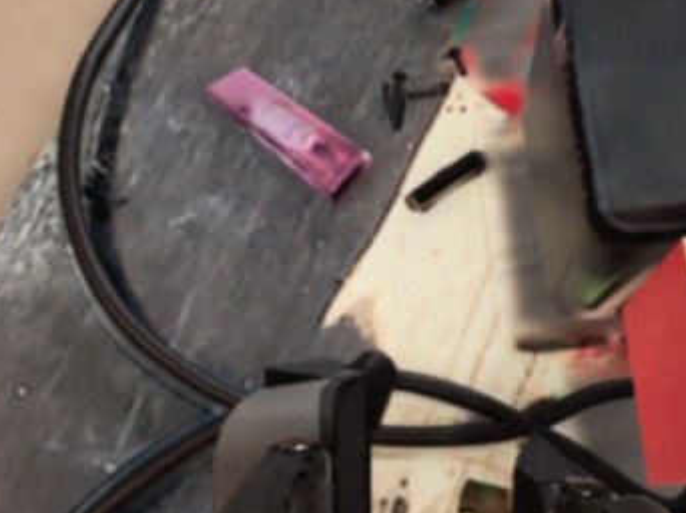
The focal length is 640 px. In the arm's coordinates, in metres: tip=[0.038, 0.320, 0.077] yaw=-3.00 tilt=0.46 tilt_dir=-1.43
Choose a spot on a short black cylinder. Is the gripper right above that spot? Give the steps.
Short black cylinder: pixel (456, 171)
Spot straight below the gripper: (446, 480)
Offset right in the picture ≈ 0.004 m
Offset up in the picture ≈ 0.108 m
Picture right, in the arm's axes = (cos(yaw), sin(yaw)) = (cos(-3.00), sin(-3.00)) = (-0.990, -0.141)
Picture up, in the arm's axes = (-sin(yaw), cos(yaw)) = (0.141, -0.990)
Move = offset right × picture right + offset up × picture up = 0.004 × (-0.990, -0.141) + 0.108 × (0.141, -0.990) = (0.011, -0.107) m
Target = tip + move = (0.038, 0.320) + (0.011, -0.107) = (0.049, 0.213) m
Length of the move = √(0.011² + (-0.107)²) = 0.108 m
Lined up (within 0.02 m)? 0.108 ≥ 0.02, so no
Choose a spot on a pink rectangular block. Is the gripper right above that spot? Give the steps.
Pink rectangular block: pixel (311, 155)
Spot straight below the gripper: (446, 480)
Offset right in the picture ≈ -0.048 m
Offset up in the picture ≈ 0.112 m
Picture right, in the arm's axes = (cos(yaw), sin(yaw)) = (cos(-3.00), sin(-3.00)) = (-0.990, -0.141)
Picture up, in the arm's axes = (-sin(yaw), cos(yaw)) = (0.141, -0.990)
Move = offset right × picture right + offset up × picture up = -0.048 × (-0.990, -0.141) + 0.112 × (0.141, -0.990) = (0.063, -0.104) m
Target = tip + move = (0.038, 0.320) + (0.063, -0.104) = (0.101, 0.216) m
Length of the move = √(0.063² + (-0.104)²) = 0.122 m
Lined up (within 0.02 m)? 0.122 ≥ 0.02, so no
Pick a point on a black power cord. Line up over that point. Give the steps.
Black power cord: pixel (69, 133)
Spot straight below the gripper: (446, 480)
Offset right in the picture ≈ -0.129 m
Offset up in the picture ≈ 0.114 m
Picture right, in the arm's axes = (cos(yaw), sin(yaw)) = (cos(-3.00), sin(-3.00)) = (-0.990, -0.141)
Picture up, in the arm's axes = (-sin(yaw), cos(yaw)) = (0.141, -0.990)
Move = offset right × picture right + offset up × picture up = -0.129 × (-0.990, -0.141) + 0.114 × (0.141, -0.990) = (0.144, -0.095) m
Target = tip + move = (0.038, 0.320) + (0.144, -0.095) = (0.182, 0.225) m
Length of the move = √(0.144² + (-0.095)²) = 0.173 m
Lined up before moving (within 0.02 m)? 0.173 ≥ 0.02, so no
